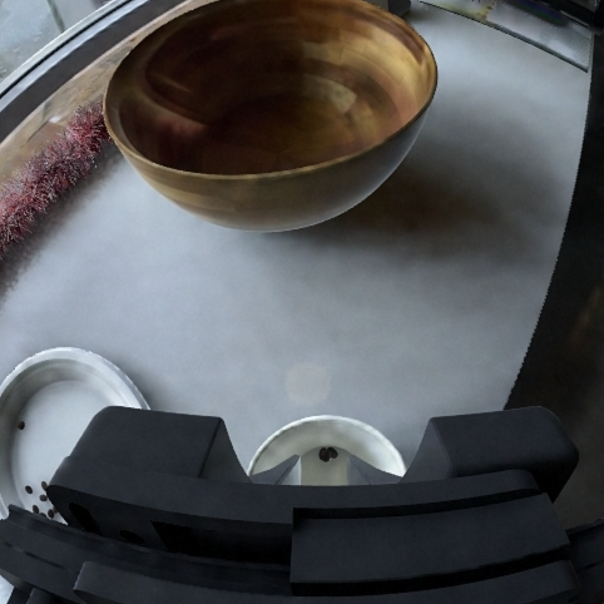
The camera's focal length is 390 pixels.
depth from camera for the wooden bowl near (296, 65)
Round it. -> 42cm
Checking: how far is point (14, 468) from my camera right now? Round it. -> 30cm
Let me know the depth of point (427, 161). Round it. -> 41cm
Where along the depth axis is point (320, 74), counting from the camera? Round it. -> 42cm
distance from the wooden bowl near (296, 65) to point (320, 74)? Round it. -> 3cm
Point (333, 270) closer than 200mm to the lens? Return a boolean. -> false
